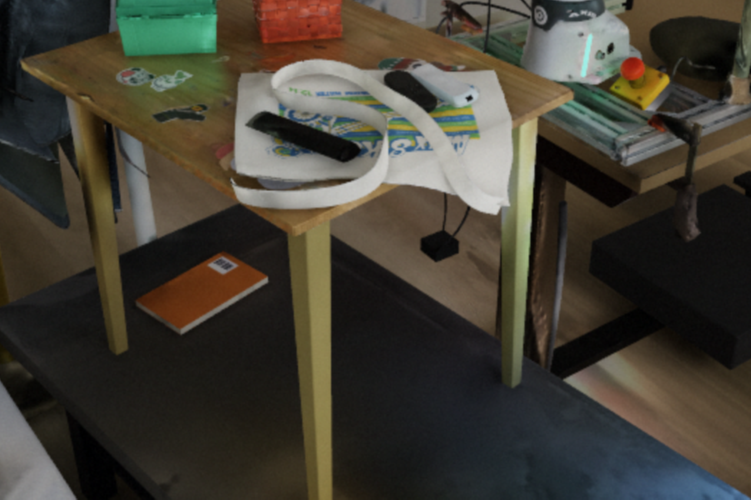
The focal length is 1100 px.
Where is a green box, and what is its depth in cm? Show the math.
Position in the image: (164, 17)
Endpoints: (116, 11), (216, 7)
Size in the image = √((216 - 116)² + (11 - 7)²) = 100 px
Real size ≈ 13.6 cm
Depth = focal length · real size / size in the image = 1100 · 13.6 / 100 = 149.6 cm
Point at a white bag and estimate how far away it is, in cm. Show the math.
Position in the image: (356, 108)
Endpoints: (235, 132), (511, 140)
Size in the image = √((511 - 235)² + (140 - 132)²) = 276 px
Real size ≈ 34.3 cm
Depth = focal length · real size / size in the image = 1100 · 34.3 / 276 = 136.7 cm
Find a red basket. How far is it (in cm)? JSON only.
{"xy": [297, 3], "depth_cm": 159.0}
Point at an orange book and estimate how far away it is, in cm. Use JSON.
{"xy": [184, 300], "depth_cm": 193.4}
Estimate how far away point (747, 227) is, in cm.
266.4
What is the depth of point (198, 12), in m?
1.549
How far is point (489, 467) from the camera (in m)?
1.626
